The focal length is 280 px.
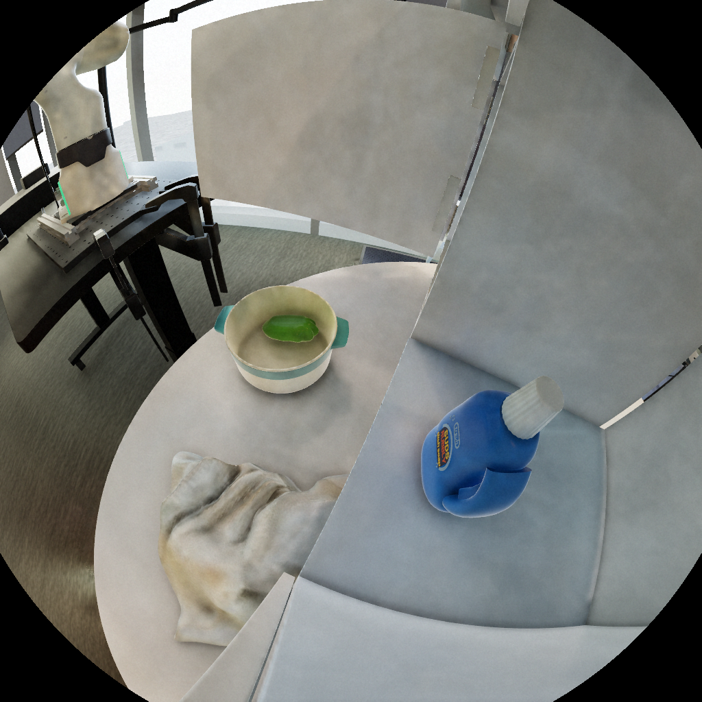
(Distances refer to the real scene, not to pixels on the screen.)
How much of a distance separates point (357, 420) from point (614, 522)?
0.320 m

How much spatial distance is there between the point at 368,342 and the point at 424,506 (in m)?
0.232

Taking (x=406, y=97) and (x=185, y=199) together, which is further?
(x=185, y=199)

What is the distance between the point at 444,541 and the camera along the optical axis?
16.6 cm

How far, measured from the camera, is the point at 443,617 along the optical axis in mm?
128

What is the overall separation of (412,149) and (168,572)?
379 millimetres

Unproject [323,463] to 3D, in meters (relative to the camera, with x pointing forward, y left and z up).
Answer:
(0.269, 0.028, -0.115)

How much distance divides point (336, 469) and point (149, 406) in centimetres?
23.5

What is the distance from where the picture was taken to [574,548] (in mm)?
155

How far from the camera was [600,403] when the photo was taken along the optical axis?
220 millimetres

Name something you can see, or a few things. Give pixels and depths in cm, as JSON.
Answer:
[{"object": "green toy vegetable", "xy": [291, 325], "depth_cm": 33.1}, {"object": "blue bottle", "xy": [465, 443], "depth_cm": 13.8}]

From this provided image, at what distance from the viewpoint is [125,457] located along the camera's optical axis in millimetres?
228

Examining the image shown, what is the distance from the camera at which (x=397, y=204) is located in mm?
177

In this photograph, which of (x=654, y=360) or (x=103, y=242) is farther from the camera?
(x=103, y=242)

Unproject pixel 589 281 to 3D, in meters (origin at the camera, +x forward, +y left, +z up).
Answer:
(0.154, -0.182, 0.053)

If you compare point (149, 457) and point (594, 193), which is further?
point (149, 457)

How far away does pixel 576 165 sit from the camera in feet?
0.348

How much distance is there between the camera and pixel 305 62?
0.367 ft
